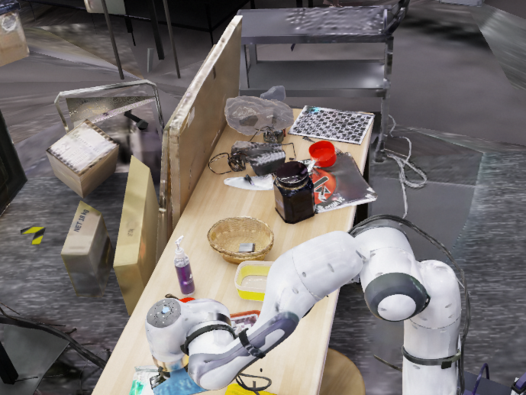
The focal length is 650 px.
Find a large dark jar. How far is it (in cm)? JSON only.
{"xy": [295, 195], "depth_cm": 215.6}
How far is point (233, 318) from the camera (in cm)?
193.3
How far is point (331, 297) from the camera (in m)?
1.96
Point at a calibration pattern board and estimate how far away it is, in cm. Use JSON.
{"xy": [346, 127], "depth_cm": 262.5}
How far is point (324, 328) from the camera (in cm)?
187.4
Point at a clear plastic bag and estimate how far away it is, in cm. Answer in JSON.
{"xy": [253, 115], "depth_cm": 252.1}
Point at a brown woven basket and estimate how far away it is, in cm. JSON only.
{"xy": [229, 244], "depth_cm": 216.2}
